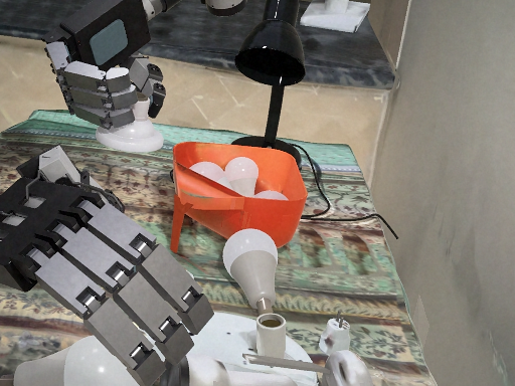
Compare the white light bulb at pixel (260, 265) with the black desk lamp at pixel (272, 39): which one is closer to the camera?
For the white light bulb at pixel (260, 265) versus the black desk lamp at pixel (272, 39), closer to the camera is the white light bulb.
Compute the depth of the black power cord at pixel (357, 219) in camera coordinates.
The estimated depth of the black power cord at pixel (357, 219) from the camera is 1.77 m.
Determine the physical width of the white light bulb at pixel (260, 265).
From the image, the width of the white light bulb at pixel (260, 265) is estimated at 0.07 m.
